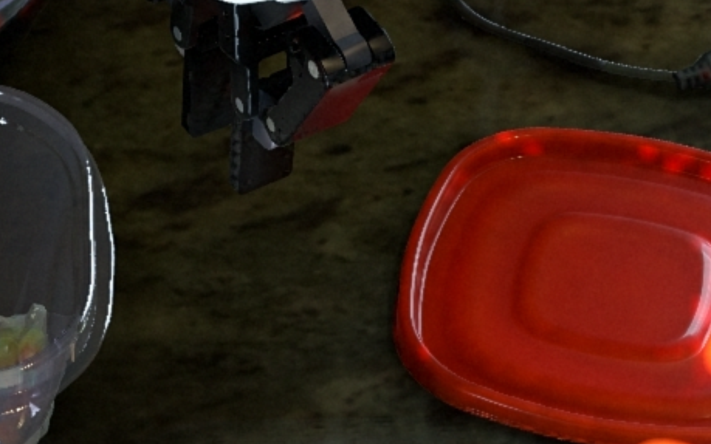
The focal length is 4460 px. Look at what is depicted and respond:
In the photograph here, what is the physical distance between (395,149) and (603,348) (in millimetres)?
134

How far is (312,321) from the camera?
1625mm

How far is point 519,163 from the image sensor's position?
1690 millimetres

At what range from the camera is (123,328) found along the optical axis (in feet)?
5.303

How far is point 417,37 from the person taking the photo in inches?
68.64

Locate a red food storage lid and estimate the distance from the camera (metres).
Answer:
(595, 297), 1.630 metres

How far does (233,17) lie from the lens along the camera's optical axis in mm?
1440

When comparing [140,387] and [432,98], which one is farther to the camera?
[432,98]

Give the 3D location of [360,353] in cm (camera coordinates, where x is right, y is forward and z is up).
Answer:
(0.2, 161.4, -4.8)

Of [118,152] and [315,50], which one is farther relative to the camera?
[118,152]

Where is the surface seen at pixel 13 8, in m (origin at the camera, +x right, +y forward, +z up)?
(-0.129, 1.688, 0.081)

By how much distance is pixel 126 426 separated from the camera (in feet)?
5.186

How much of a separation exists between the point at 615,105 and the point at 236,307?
0.187 m

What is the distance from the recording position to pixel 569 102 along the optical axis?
172.0cm

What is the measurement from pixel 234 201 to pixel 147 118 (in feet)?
0.184

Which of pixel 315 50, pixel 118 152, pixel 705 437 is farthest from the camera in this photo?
pixel 118 152

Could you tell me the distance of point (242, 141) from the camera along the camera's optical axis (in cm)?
148.5

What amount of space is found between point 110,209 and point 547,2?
0.696 ft
